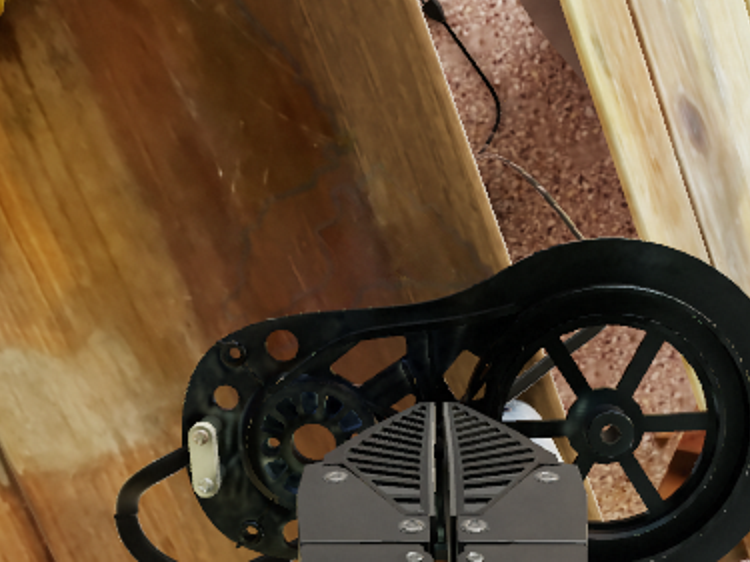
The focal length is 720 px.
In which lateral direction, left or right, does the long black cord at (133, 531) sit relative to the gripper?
Left.

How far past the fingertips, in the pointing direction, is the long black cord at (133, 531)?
Approx. 1 centimeter.

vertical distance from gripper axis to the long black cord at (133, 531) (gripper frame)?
3 centimeters down.

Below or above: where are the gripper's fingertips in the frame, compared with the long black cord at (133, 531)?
The gripper's fingertips appear above the long black cord at (133, 531) in the frame.

